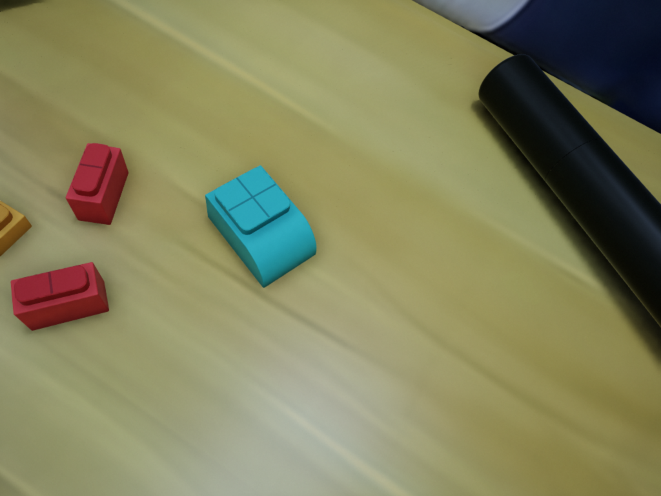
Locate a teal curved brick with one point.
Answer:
[249,216]

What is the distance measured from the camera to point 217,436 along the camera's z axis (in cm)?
21.1

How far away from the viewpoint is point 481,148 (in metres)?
0.303

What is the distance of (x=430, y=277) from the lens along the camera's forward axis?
25.8 centimetres

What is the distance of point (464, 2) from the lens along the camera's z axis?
0.339m

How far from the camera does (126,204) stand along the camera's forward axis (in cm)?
25.4

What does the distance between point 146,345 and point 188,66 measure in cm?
16.6

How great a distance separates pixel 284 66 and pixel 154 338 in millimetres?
178

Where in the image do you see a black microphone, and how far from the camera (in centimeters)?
(595, 196), 25.7 centimeters

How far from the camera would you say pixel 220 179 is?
0.880 ft

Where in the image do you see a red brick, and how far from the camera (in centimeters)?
[104,182], 23.6 centimeters

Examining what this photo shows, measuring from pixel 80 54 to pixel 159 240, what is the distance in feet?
0.428

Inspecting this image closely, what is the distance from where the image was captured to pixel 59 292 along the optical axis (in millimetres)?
206

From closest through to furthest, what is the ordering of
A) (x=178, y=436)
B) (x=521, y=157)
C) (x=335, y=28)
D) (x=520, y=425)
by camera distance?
(x=178, y=436), (x=520, y=425), (x=521, y=157), (x=335, y=28)

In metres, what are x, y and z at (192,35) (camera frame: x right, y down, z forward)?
(-0.083, -0.128, 0.314)

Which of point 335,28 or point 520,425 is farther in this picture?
point 335,28

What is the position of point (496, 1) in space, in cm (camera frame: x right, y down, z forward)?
(10.4, -15.5, 32.9)

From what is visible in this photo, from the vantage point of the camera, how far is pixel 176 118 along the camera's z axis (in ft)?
0.928

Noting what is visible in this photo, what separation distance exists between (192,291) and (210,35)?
168 millimetres

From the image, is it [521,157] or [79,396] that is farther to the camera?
[521,157]
